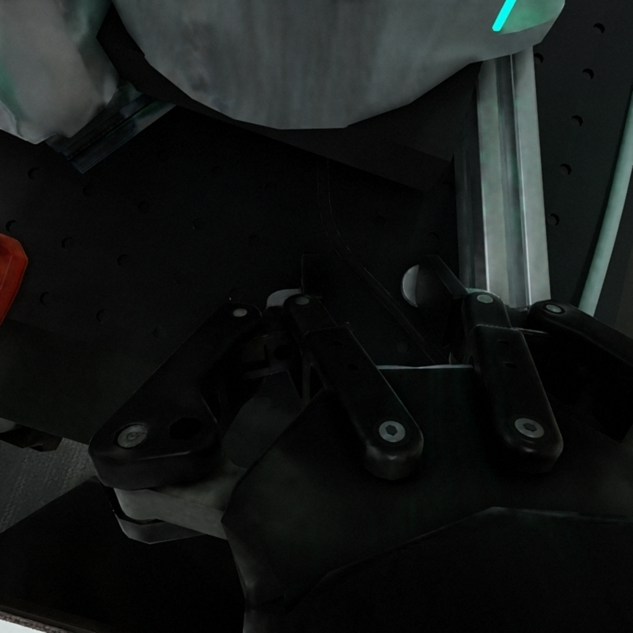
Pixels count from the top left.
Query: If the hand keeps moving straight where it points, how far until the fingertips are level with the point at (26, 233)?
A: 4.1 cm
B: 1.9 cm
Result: B
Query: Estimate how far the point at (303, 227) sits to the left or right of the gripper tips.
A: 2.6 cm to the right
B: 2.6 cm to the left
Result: B
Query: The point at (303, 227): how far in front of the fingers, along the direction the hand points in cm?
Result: 2.0 cm
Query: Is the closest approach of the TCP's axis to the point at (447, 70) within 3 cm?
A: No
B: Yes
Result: A
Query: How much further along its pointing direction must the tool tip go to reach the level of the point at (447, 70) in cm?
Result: 0.6 cm
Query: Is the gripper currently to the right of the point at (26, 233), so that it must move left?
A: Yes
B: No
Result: A
